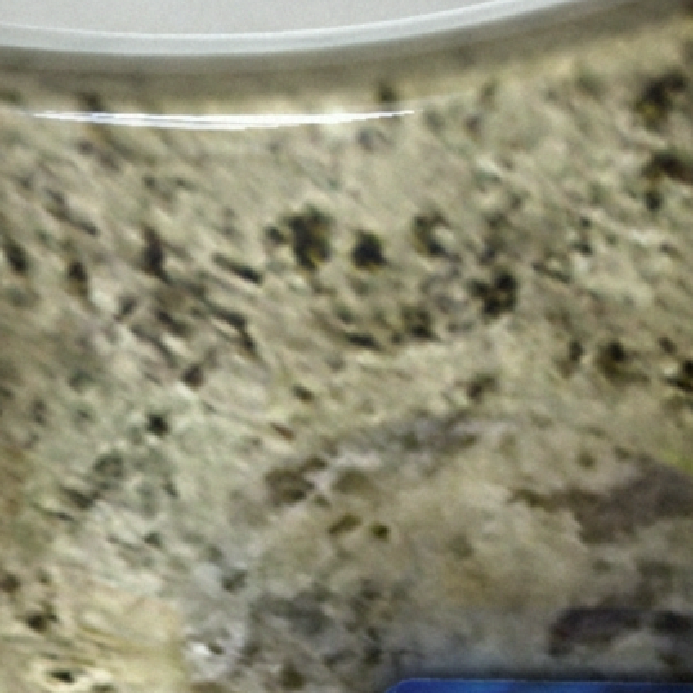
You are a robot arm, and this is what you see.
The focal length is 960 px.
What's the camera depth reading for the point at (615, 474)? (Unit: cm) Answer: 13.0 centimetres
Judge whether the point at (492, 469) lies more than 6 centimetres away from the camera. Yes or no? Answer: yes
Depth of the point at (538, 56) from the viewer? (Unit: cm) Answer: 10.7 centimetres
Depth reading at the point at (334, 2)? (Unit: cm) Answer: 17.0 centimetres
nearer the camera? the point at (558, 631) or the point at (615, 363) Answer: the point at (615, 363)
